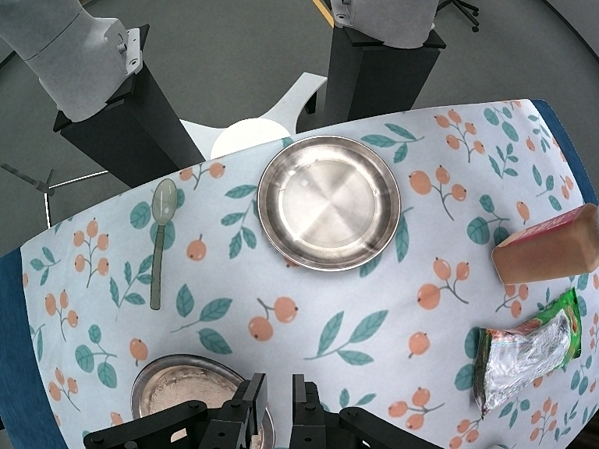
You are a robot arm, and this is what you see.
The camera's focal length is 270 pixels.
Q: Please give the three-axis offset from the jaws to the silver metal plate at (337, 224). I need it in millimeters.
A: 48 mm to the right, 111 mm up and 105 mm forward to get there.
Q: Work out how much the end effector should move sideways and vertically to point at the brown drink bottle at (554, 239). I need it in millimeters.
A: Shift it 224 mm to the right and 86 mm up.
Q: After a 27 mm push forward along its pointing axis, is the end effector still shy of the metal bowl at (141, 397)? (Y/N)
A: Y
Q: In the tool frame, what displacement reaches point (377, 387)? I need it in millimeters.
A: The hand-frame displacement from the fingertips to point (377, 387) is 85 mm to the right, 46 mm down and 86 mm forward.
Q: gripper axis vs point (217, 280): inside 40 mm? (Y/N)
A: N
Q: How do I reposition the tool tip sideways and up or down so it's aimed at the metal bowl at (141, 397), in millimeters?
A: I'd say 130 mm to the left and 52 mm down.
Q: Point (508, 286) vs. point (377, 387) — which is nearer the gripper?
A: Point (377, 387) is nearer.
